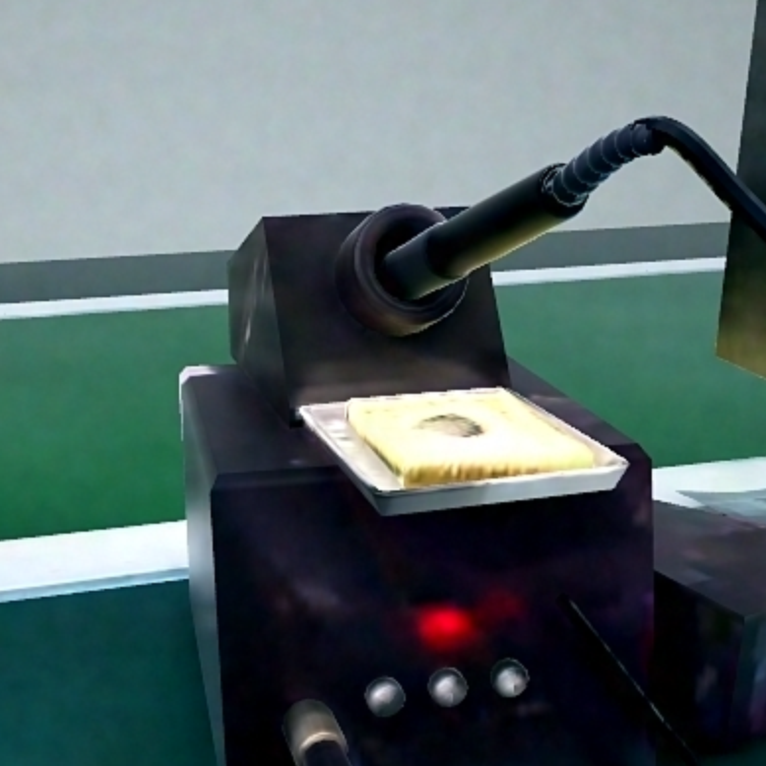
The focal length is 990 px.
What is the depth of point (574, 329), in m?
0.85
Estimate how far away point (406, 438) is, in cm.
26.4
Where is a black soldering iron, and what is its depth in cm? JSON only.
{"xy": [455, 256], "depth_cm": 25.6}
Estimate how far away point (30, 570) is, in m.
0.44
